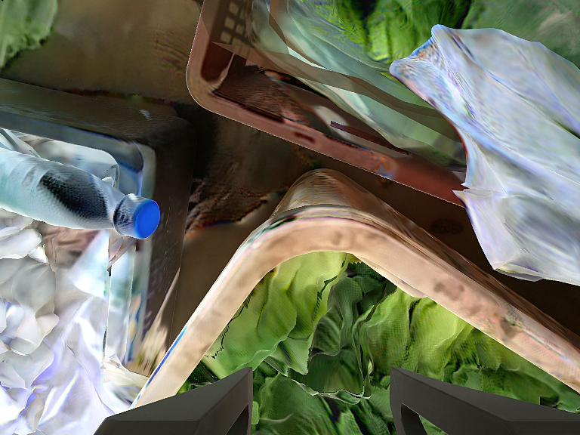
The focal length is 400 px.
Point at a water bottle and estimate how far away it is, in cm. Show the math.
Location: (64, 186)
Edges: (56, 225), (71, 165)
Span in the image = √((71 - 56)² + (225 - 165)²) = 62 px
Real span ≈ 5.7 cm
Distance = focal length × real span / span in the image = 400 × 5.7 / 62 = 36.8 cm
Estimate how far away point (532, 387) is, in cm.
37.8
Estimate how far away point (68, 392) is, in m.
0.484
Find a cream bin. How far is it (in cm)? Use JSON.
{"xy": [434, 269], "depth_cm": 25.3}
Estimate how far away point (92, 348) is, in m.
0.487
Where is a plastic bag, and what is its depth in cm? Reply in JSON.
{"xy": [539, 180], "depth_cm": 15.3}
